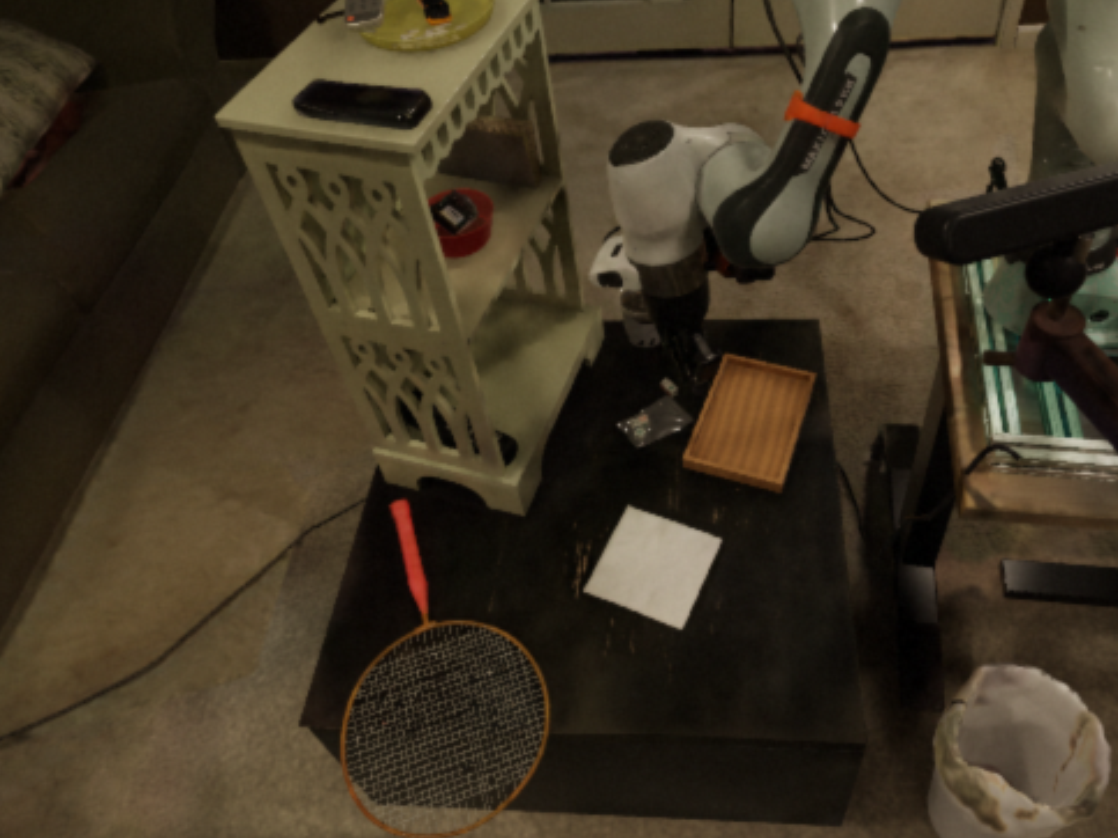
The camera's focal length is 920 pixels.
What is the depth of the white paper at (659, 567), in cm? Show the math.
Actual size ≈ 16.1 cm
Opposite edges: (606, 547), (700, 584)
Size in the image = sqrt((700 - 606)^2 + (584 - 547)^2) = 101 px
Depth = focal length * actual size / size in the image = 920 * 16.1 / 101 = 146.7 cm
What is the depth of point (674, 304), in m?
1.01
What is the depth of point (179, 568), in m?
1.94
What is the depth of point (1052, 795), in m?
1.38
